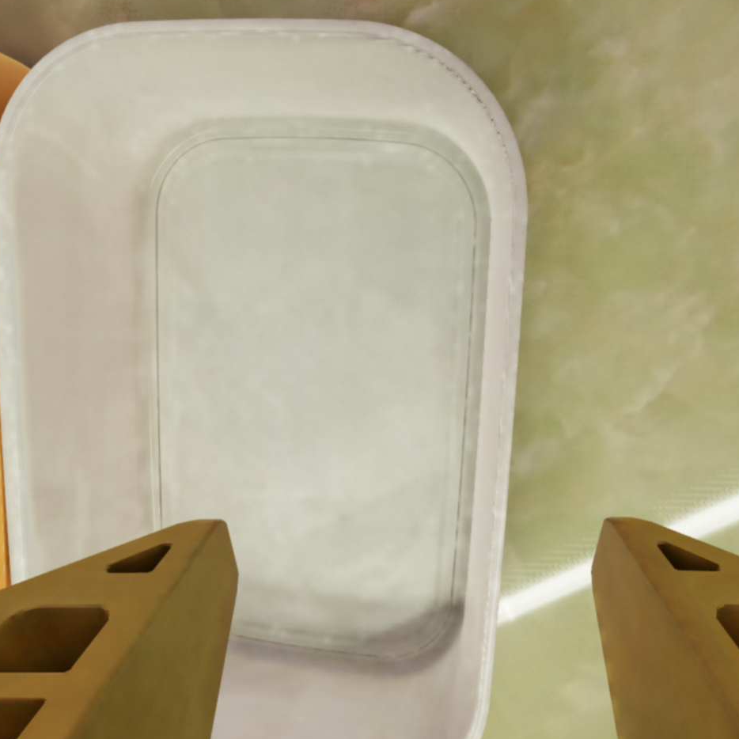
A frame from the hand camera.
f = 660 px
[INFO] nearest pick (pixel (498, 682), pixel (43, 725)): Pixel (43, 725)
[INFO] nearest pick (pixel (695, 73), pixel (112, 286)): Pixel (695, 73)
[INFO] nearest pick (pixel (154, 725), the white box at pixel (289, 334)): Pixel (154, 725)
[INFO] nearest pick (pixel (447, 271), pixel (150, 506)): Pixel (447, 271)
[INFO] d(the white box at pixel (289, 334), pixel (498, 682)): 16.7 cm
